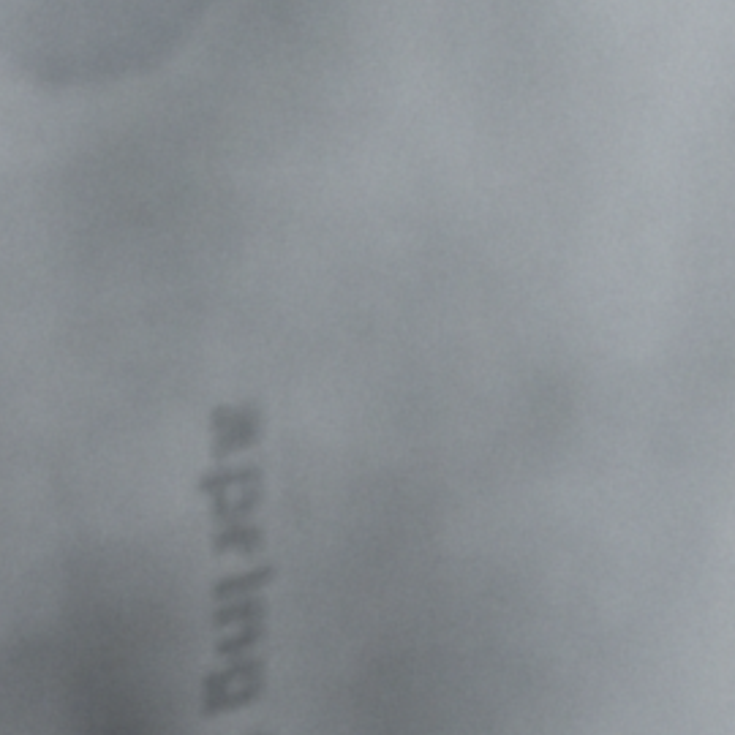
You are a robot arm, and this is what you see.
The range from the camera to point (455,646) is 5.1 inches.
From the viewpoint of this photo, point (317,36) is 4.1 inches away.
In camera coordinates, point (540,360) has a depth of 4.9 inches.
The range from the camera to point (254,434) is 4.4 inches.
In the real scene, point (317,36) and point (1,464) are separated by 1.2 inches, point to point.
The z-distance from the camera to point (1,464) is 4.0 inches.
